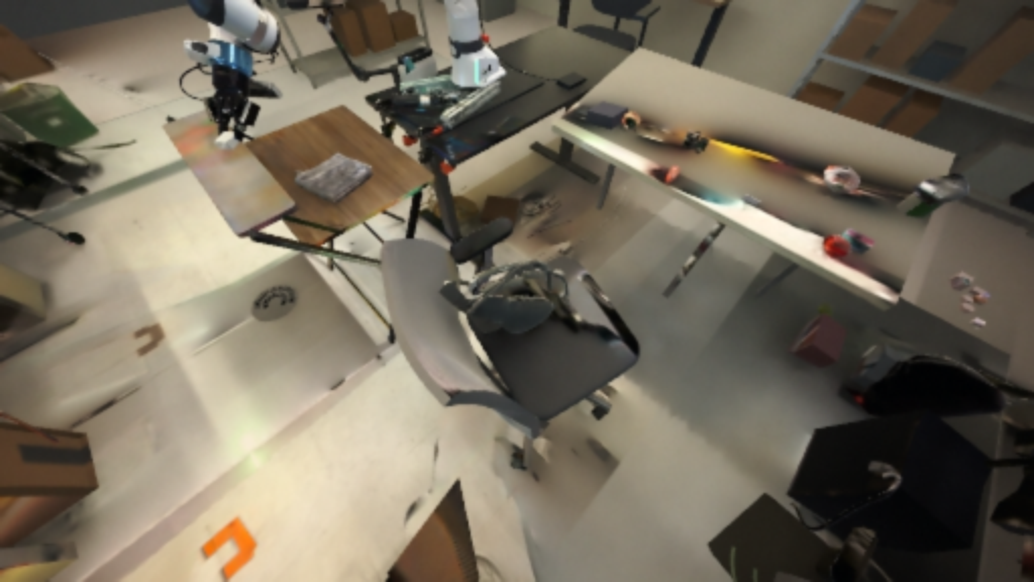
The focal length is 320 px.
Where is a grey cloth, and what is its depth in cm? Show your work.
Location: (334, 174)
Edges: (308, 189), (367, 165)
Apparent span = √((367 - 308)² + (189 - 165)²) = 64 px
True span ≈ 19.0 cm
Distance from the camera = focal length · true span / apparent span = 320 · 19.0 / 64 = 95.0 cm
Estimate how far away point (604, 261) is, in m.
1.767
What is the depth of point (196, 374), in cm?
138.9
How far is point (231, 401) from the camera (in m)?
1.331
